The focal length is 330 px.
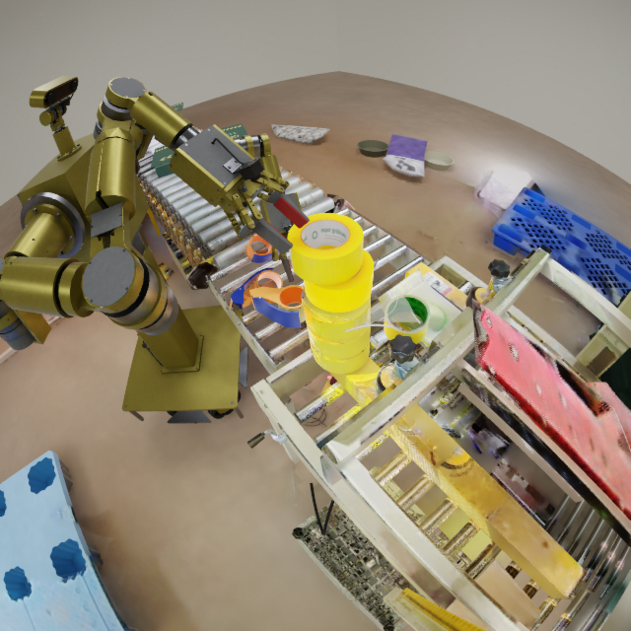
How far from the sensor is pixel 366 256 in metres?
0.55

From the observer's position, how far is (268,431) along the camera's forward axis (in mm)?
779

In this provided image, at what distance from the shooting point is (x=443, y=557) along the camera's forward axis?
317 millimetres

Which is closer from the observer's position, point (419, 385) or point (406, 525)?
point (406, 525)

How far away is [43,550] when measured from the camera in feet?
2.66

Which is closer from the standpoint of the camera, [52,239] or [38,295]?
[38,295]

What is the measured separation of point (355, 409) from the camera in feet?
2.24

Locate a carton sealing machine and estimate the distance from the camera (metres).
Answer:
(465, 390), 0.575 metres

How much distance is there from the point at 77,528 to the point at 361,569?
46.30 inches

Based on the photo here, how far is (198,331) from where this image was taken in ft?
4.41

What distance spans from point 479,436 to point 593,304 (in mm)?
440

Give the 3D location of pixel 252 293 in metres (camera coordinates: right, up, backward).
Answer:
(-0.159, 0.056, -0.820)

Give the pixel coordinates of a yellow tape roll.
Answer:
(344, 264)

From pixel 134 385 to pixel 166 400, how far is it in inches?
7.04

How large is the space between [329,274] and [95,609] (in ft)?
5.01

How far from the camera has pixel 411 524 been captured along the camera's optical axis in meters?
0.35

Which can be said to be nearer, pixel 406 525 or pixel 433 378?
pixel 406 525

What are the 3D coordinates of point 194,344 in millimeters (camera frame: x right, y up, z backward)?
(-484, -117, -1247)

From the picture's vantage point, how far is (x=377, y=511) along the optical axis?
0.37m
